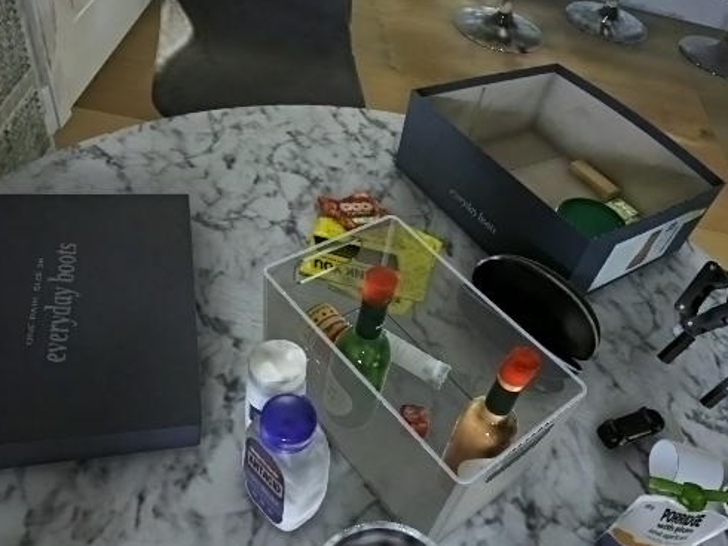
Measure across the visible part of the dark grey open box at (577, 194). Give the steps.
Actual span ≈ 37.9 cm
Edge pixels: (424, 87), (665, 256)
Apparent span = sqrt((665 - 424)^2 + (256 - 87)^2) = 294 px
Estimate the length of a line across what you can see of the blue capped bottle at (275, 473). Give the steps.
Actual span ≈ 6.9 cm
Edge pixels: (243, 469), (328, 480)
Apparent span = sqrt((328 - 243)^2 + (480 - 469)^2) = 86 px
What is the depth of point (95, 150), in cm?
81.3
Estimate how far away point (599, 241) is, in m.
0.71
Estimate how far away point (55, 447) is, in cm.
53.3
